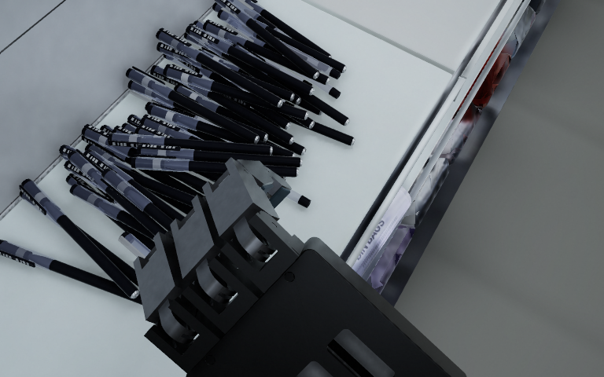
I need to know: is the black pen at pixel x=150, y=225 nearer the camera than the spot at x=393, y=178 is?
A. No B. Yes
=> B
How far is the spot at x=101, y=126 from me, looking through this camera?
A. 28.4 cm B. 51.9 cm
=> B
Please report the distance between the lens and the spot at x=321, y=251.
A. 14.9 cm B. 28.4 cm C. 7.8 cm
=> B
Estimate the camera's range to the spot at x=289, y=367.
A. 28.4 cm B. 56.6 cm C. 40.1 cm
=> A
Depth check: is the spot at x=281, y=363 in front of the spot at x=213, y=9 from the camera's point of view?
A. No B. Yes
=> B
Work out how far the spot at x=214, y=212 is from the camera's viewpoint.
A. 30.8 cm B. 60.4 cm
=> A
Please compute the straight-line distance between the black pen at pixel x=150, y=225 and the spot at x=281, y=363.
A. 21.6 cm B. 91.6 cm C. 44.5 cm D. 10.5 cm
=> A
